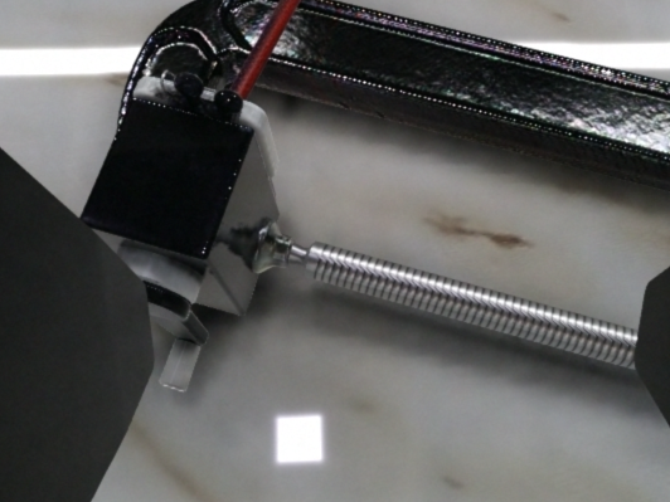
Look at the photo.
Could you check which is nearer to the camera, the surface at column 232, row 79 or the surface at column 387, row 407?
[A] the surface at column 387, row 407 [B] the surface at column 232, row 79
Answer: [A]
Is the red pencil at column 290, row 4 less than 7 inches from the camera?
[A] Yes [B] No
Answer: [B]
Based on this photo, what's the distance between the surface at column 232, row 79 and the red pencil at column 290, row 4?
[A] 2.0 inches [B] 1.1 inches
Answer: [A]
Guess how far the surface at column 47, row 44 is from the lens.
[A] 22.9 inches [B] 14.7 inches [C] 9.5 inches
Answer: [B]
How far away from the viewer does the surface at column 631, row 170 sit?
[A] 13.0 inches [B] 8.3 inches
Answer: [A]
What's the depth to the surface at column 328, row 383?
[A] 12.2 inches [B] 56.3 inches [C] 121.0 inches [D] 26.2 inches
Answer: [A]
